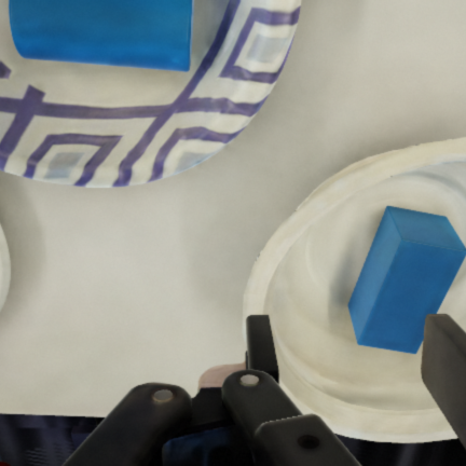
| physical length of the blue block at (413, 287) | 67 millimetres |
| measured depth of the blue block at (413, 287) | 245 millimetres |
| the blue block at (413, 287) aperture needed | 40 millimetres |
